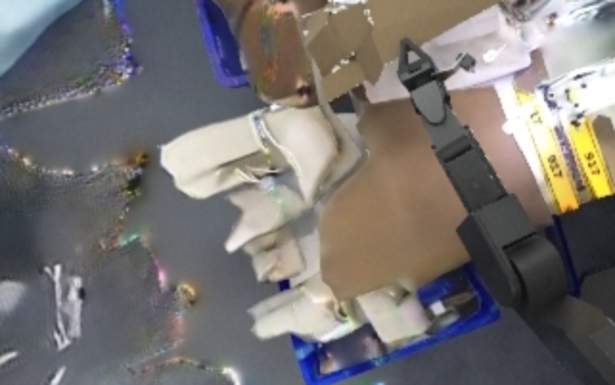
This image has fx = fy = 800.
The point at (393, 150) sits 1.79 m from the camera.
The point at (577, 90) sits 1.48 m from the camera.
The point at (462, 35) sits 1.68 m from the camera.
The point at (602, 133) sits 1.65 m from the camera.
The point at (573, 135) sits 1.68 m from the camera.
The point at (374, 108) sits 1.81 m from the camera.
